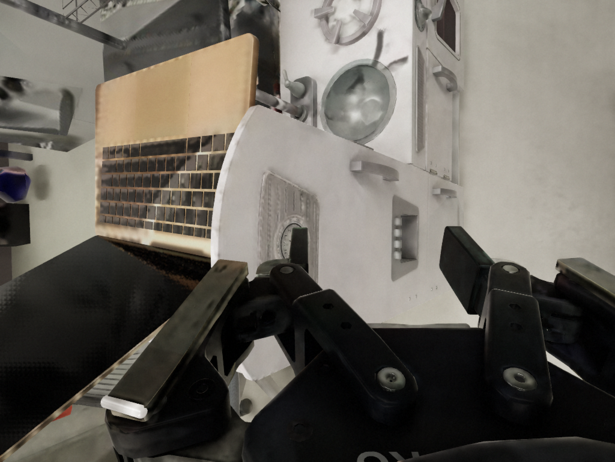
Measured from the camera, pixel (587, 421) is 7 cm away.
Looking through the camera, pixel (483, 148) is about 100 cm away.
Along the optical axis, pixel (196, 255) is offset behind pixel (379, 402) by 31 cm.
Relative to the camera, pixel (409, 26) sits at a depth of 65 cm.
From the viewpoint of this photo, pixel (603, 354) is 11 cm away.
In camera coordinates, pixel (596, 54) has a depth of 86 cm.
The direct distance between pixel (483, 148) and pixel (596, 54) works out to 31 cm.
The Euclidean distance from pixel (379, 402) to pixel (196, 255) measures 34 cm.
